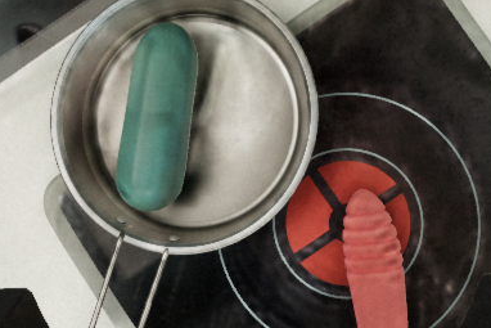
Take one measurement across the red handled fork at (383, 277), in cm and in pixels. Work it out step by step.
Real size ≈ 2.1 cm
Endpoints: (348, 283), (404, 275)
Size in pixels = √((404 − 348)² + (283 − 275)²) = 57 px
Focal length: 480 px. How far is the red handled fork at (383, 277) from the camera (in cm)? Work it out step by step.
Depth = focal length × real size / size in pixels = 480 × 2.1 / 57 = 17.7 cm
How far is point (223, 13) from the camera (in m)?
0.198
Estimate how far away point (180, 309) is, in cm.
19.6
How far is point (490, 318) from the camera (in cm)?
4.8
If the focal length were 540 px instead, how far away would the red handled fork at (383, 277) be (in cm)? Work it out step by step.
Depth = focal length × real size / size in pixels = 540 × 2.1 / 57 = 19.9 cm
